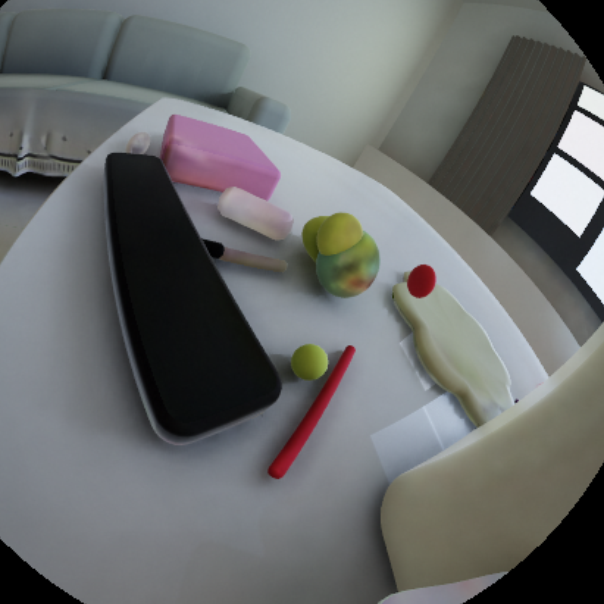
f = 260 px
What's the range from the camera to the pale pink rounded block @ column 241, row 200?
14.1 cm
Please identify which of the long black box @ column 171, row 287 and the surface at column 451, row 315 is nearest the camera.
the long black box @ column 171, row 287
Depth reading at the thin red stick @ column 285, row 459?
6.9 cm
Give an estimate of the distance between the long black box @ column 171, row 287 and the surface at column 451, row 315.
24.5 cm
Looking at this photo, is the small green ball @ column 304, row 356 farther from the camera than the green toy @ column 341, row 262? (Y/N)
N
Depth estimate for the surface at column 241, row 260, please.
12.4 cm
